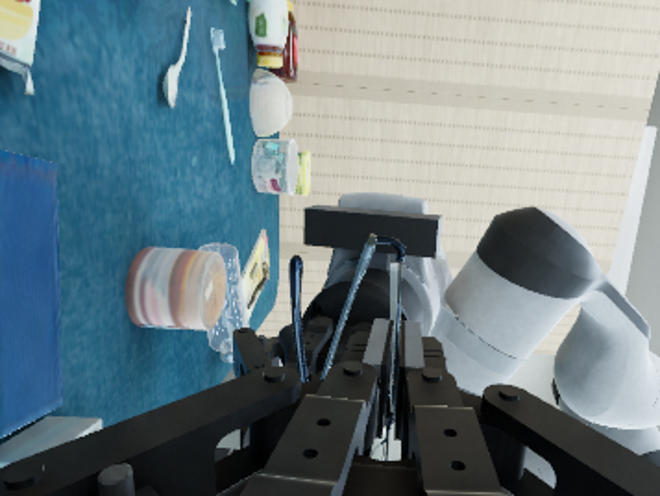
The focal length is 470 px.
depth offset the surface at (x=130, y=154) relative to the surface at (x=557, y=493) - 38.5cm
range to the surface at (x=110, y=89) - 43.5cm
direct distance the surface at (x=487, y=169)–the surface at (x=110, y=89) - 114.0cm
